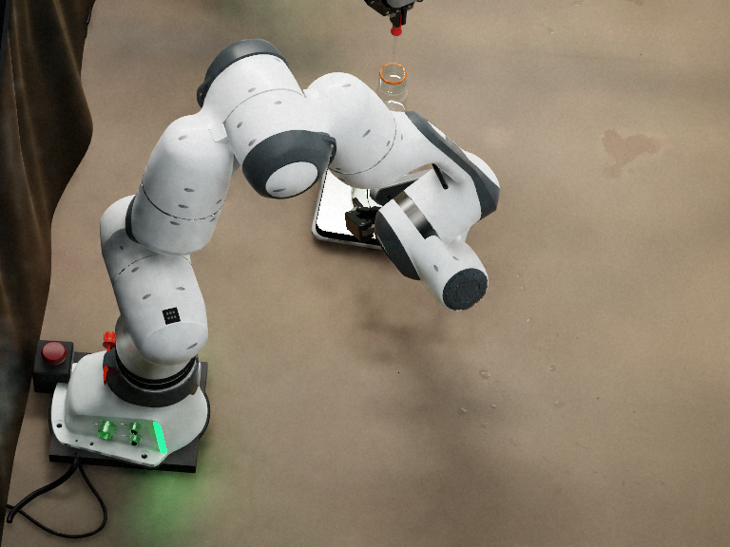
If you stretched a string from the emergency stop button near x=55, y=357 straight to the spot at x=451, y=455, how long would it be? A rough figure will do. around 0.6 m
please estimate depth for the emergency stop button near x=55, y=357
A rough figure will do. around 3.7 m
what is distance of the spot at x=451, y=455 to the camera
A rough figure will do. around 3.8 m
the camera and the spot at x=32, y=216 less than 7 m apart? yes
